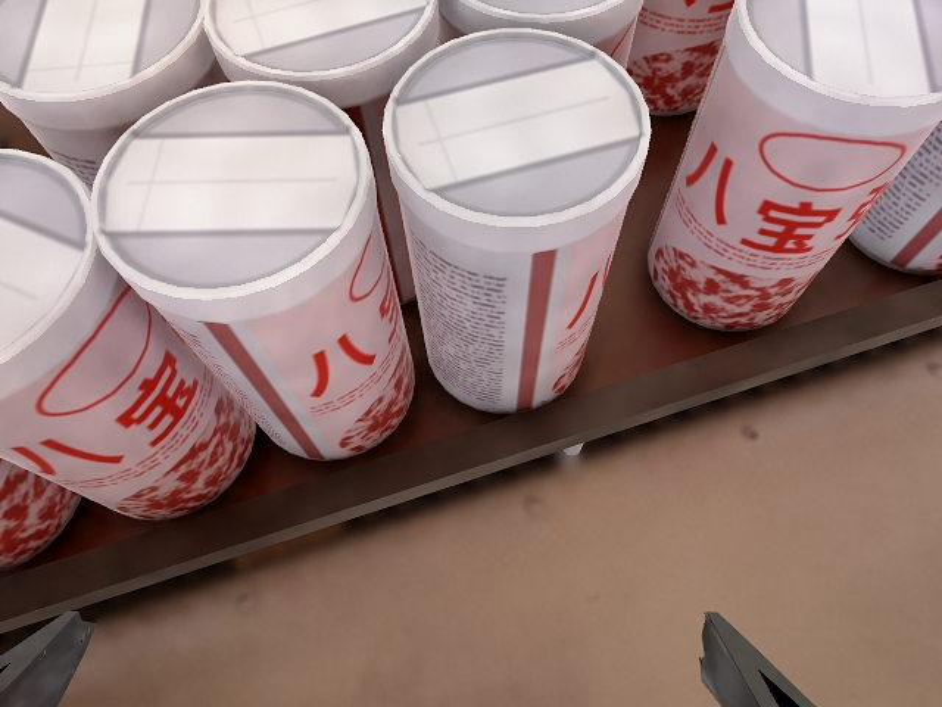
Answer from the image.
The white lidded can at (287, 327): how far above or below the gripper axis, as the wrist camera sees it in millimetres? Count up as positive.

14

Where does the white lidded can at (287, 327) sit, left or right, with respect to the gripper?

left

Along the gripper's forward direction, how far do the fingertips have left to the white lidded can at (287, 327) in millimetres?

81

tcp to the spot at (280, 391) along the approach axis, how far
In millimetres, please.

99

End effector frame, image vertical: up or down toward the spot at (626, 44)?

up

fingers to the spot at (917, 109) how far
In millimetres, please.

173

Is the spot at (280, 391) left or right of the robot hand?

left

How far across, left or right, is the spot at (626, 44) from the jaws in millimetres? Count left as positive.

-58

